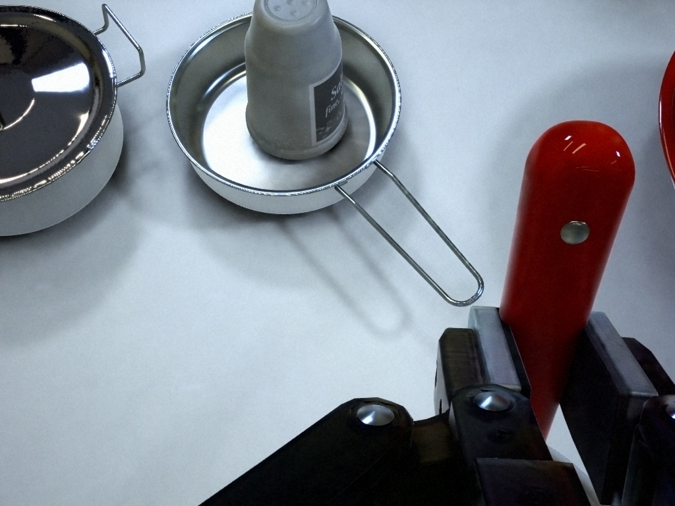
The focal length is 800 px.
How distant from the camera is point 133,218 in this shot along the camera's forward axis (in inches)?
13.46

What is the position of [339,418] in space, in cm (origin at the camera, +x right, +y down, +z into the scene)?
(0.0, 2.4, 11.6)

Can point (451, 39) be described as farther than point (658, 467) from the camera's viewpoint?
Yes

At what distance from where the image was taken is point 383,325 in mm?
321

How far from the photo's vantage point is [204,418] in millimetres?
303

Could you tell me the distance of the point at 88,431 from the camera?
300 mm

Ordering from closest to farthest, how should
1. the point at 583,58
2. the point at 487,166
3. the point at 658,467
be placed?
the point at 658,467 → the point at 487,166 → the point at 583,58

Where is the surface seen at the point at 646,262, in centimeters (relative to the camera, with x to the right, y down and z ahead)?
(12.9, 0.4, 33.5)

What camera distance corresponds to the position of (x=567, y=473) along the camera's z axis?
97 mm

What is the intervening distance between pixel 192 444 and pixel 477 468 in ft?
0.71

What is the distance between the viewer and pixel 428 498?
117 millimetres

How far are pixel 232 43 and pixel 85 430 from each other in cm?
18.1

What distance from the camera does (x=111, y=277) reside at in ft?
1.08

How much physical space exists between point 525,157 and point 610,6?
0.343ft

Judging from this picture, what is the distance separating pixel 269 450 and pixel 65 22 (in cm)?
19.8

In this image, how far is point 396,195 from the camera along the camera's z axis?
34.9cm

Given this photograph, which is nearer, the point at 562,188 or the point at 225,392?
the point at 562,188
